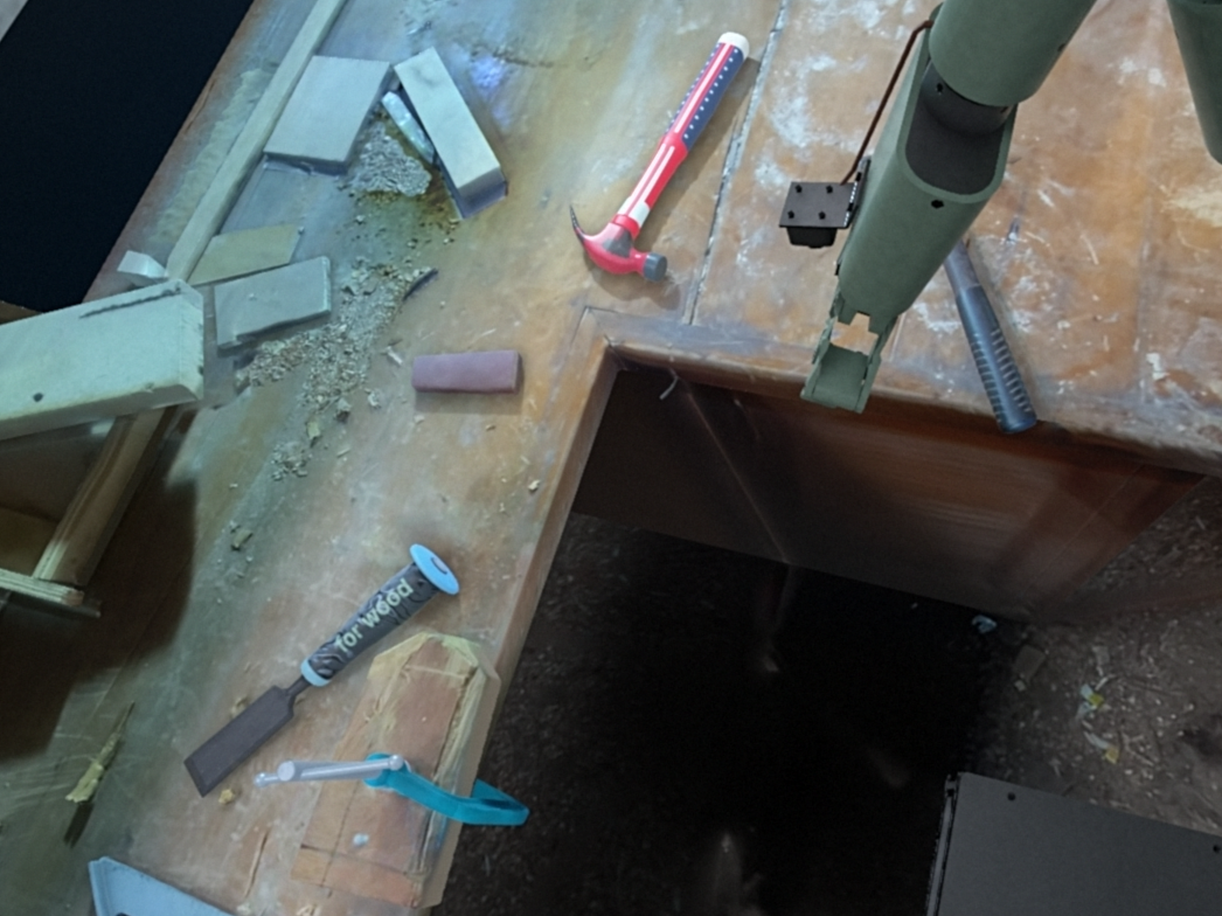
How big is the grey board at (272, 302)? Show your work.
Actual size ≈ 11.7 cm
Endpoints: (216, 318), (330, 286)
Size in pixels = √((330 − 216)² + (318 − 286)²) = 118 px
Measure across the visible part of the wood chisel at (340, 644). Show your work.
Actual size ≈ 27.0 cm
Endpoints: (187, 770), (442, 562)
Size in pixels = √((442 − 187)² + (770 − 562)²) = 329 px
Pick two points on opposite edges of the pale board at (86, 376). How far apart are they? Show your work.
Actual size ≈ 9.9 cm
Endpoints: (72, 307), (95, 420)
Size in pixels = √((95 − 72)² + (420 − 307)²) = 115 px
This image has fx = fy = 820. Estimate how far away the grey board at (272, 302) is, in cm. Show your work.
Distance from the camera = focal length × actual size ÷ size in pixels = 820 × 11.7 ÷ 118 = 81.3 cm
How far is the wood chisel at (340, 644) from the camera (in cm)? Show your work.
Distance from the camera = focal length × actual size ÷ size in pixels = 820 × 27.0 ÷ 329 = 67.3 cm
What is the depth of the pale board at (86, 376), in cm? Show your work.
Distance from the camera = focal length × actual size ÷ size in pixels = 820 × 9.9 ÷ 115 = 70.6 cm
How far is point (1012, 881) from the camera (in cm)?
94.9
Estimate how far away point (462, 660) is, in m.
0.627
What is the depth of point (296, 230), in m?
0.827
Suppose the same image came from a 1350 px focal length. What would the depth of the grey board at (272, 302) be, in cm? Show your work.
Distance from the camera = focal length × actual size ÷ size in pixels = 1350 × 11.7 ÷ 118 = 133.9 cm
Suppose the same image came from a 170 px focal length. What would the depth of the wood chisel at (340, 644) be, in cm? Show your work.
Distance from the camera = focal length × actual size ÷ size in pixels = 170 × 27.0 ÷ 329 = 14.0 cm
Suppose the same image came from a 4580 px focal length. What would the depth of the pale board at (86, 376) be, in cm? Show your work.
Distance from the camera = focal length × actual size ÷ size in pixels = 4580 × 9.9 ÷ 115 = 394.3 cm
